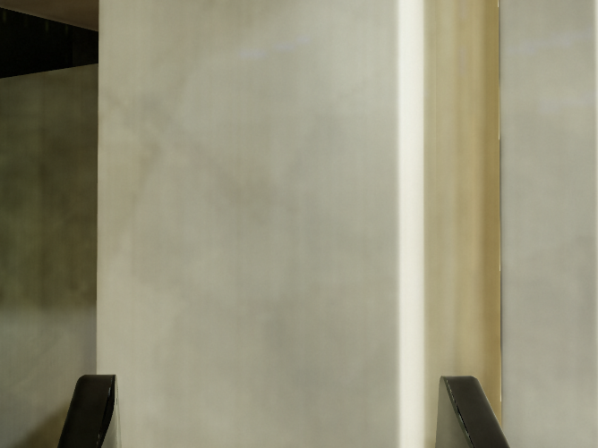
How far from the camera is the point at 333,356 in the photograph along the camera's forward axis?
0.23 m

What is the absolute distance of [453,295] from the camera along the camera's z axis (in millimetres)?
222

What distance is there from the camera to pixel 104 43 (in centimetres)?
27.0

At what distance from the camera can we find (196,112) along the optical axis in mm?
251

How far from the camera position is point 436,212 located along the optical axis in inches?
8.77

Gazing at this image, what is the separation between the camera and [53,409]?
62.3cm

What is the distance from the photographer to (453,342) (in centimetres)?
22.2

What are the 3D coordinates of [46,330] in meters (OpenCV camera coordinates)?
(-0.159, 0.067, 0.629)

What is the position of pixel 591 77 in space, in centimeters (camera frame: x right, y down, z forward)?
(5.5, -2.8, 19.4)

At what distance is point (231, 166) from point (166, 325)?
0.04 m

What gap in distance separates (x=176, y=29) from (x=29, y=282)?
41.8 centimetres

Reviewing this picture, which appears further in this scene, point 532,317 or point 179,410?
point 179,410

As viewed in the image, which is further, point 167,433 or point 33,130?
point 33,130

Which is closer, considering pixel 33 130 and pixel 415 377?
pixel 415 377

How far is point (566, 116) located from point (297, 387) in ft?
0.28

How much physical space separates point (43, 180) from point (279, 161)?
42.8 cm

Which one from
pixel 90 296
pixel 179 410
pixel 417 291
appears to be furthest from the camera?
pixel 90 296

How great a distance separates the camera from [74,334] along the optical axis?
61.4 cm

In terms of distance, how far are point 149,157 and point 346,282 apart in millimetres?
68

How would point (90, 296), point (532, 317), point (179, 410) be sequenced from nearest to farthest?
point (532, 317)
point (179, 410)
point (90, 296)

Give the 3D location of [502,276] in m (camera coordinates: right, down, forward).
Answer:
(0.041, 0.011, 0.204)

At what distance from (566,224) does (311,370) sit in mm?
67

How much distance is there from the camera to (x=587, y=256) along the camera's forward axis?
194 mm
